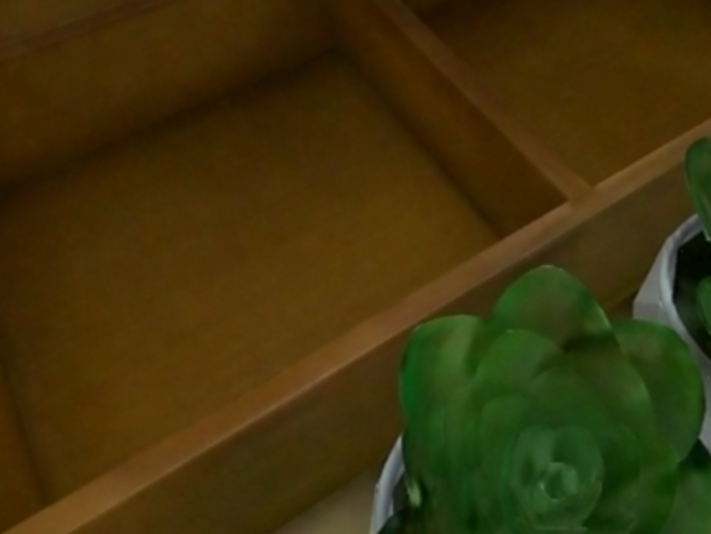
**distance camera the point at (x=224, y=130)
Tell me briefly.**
Somewhere near 26.4 centimetres.

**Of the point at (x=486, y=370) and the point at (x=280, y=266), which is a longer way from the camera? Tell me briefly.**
The point at (x=280, y=266) is the more distant one.

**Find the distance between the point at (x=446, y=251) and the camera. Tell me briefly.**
It's roughly 22.4 centimetres from the lens.

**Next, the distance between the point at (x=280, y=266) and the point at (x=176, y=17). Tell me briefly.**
~8.2 centimetres

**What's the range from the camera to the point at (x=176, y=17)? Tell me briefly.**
That's 24.4 centimetres.

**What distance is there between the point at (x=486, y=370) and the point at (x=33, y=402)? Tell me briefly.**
About 13.4 centimetres.

